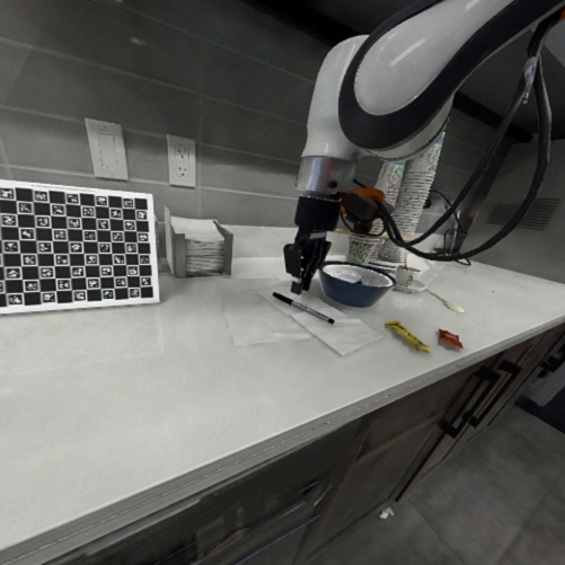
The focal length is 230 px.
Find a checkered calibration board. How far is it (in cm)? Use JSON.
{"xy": [31, 238], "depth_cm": 35.7}
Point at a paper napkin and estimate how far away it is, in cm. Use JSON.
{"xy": [350, 329], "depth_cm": 41.1}
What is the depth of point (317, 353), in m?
0.347
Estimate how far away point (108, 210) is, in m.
0.397
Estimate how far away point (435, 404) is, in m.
0.523
